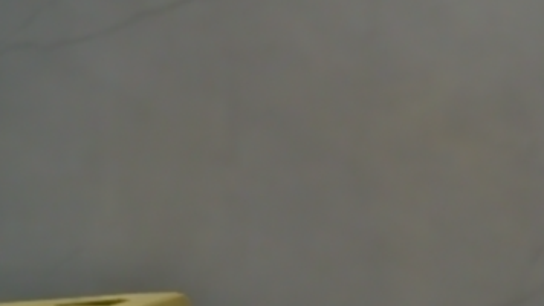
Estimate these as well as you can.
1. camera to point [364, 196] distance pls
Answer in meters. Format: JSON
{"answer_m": 0.123}
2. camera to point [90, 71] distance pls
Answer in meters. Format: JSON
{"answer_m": 0.121}
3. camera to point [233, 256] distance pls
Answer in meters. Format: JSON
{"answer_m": 0.124}
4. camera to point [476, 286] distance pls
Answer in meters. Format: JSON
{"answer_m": 0.124}
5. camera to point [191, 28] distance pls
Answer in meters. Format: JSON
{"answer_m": 0.120}
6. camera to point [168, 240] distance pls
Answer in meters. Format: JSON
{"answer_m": 0.124}
